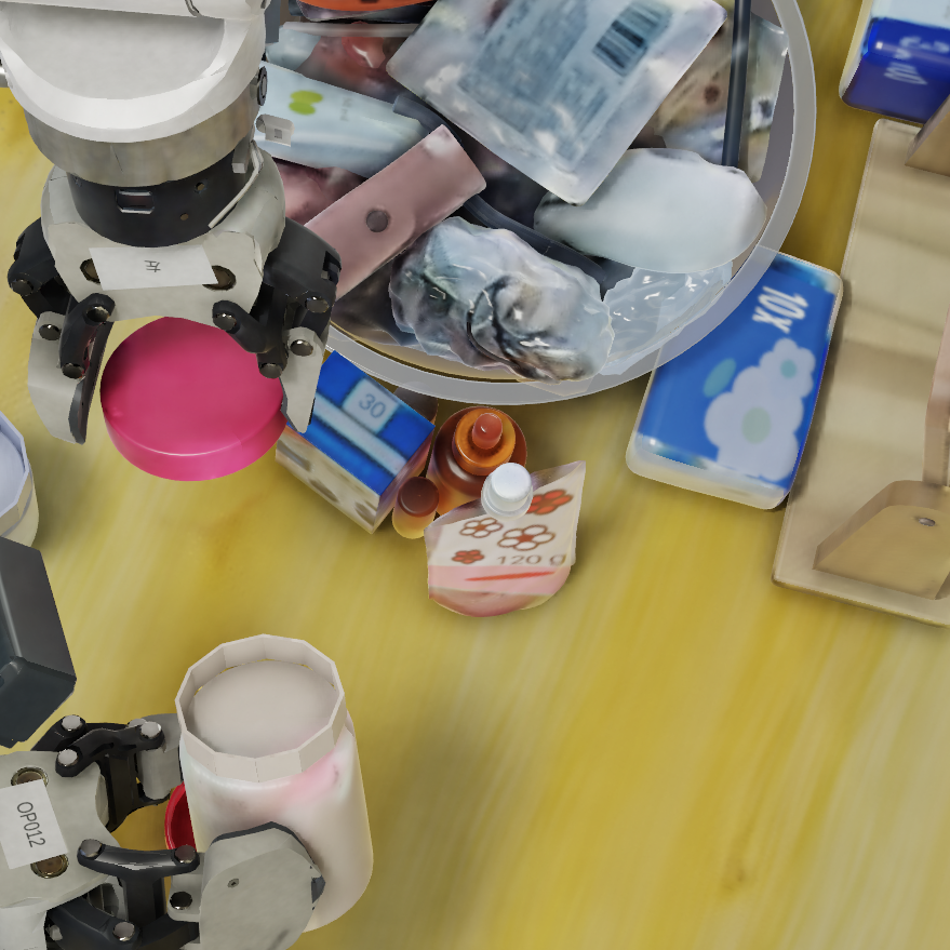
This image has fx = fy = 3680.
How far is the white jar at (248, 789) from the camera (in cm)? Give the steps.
Real size ≈ 6.2 cm
Edges: (187, 800), (360, 769)
Apparent size = √((360 - 187)² + (800 - 769)²) = 176 px
Depth = focal length × real size / apparent size = 3680 × 6.2 / 176 = 129.6 cm
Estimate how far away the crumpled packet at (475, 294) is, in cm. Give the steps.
Real size ≈ 9.1 cm
Edges: (391, 271), (613, 332)
Apparent size = √((613 - 391)² + (332 - 271)²) = 230 px
Depth = focal length × real size / apparent size = 3680 × 9.1 / 230 = 145.6 cm
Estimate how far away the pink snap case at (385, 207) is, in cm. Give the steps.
Real size ≈ 3.1 cm
Edges: (366, 181), (412, 242)
Apparent size = √((412 - 366)² + (242 - 181)²) = 76 px
Depth = focal length × real size / apparent size = 3680 × 3.1 / 76 = 150.1 cm
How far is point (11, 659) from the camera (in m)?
1.20
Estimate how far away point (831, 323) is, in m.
1.52
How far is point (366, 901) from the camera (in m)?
1.48
